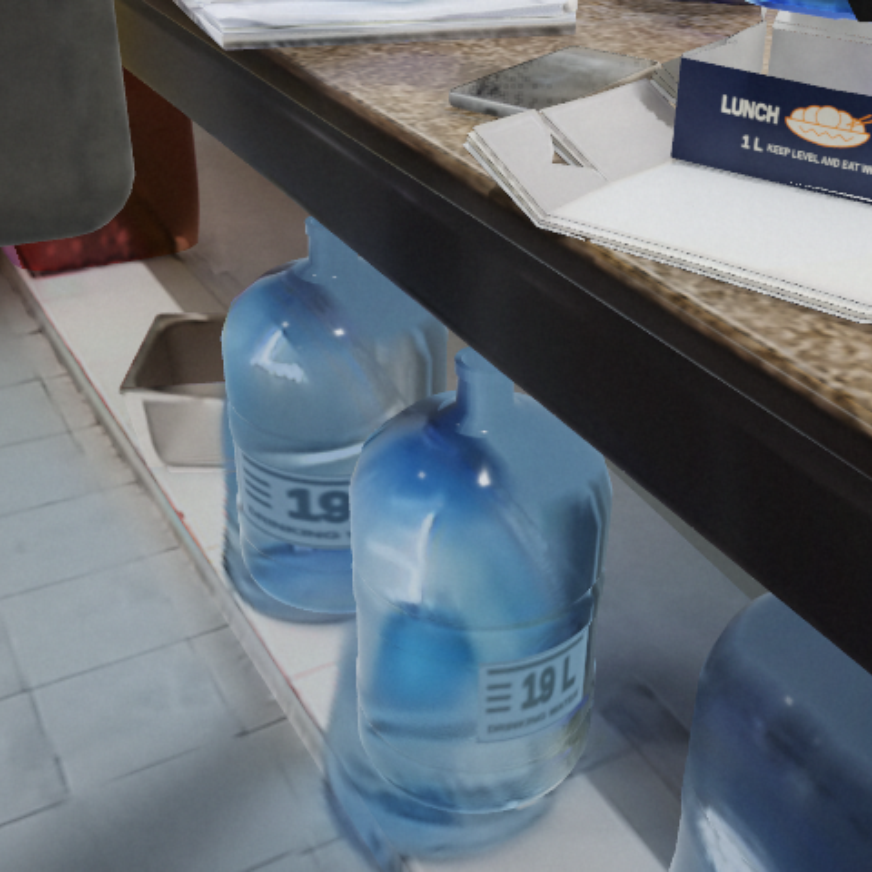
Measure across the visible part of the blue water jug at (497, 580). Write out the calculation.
Actual span: about 25.3 cm
Edges: (352, 580), (604, 580)
Span in the image = 604 - 352 = 252 px
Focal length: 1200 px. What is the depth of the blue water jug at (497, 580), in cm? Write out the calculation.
Depth = focal length * actual span / span in the image = 1200 * 25.3 / 252 = 120.5 cm
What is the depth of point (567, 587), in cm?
115.7
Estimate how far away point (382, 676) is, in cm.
122.3
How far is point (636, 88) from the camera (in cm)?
71.8
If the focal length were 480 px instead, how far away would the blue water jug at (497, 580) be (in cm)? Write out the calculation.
Depth = focal length * actual span / span in the image = 480 * 25.3 / 252 = 48.2 cm
